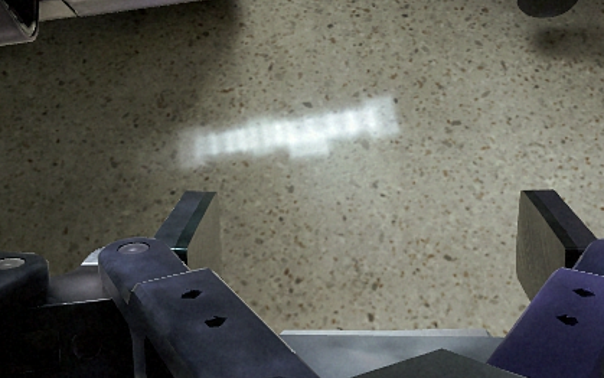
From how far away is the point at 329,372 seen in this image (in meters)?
0.091

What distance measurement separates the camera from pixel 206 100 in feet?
1.373

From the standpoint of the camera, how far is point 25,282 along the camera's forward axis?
0.116 m

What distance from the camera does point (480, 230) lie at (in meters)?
0.380

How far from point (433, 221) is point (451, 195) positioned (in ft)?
0.060

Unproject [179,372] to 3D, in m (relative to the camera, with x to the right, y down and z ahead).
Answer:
(-0.014, 0.021, 0.086)

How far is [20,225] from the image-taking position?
39.6 centimetres

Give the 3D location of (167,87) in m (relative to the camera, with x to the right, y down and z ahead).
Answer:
(-0.077, -0.059, 0.423)

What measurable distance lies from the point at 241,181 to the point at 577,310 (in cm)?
31.5

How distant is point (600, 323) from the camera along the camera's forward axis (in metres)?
0.088

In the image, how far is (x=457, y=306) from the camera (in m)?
0.366

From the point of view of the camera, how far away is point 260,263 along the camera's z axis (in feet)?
1.250

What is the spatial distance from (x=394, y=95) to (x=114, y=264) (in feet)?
1.024

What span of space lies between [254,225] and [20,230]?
12.3cm

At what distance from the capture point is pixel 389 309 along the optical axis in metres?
0.368

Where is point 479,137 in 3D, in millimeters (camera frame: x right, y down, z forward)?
(99, -29, 400)

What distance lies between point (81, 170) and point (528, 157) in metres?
0.246
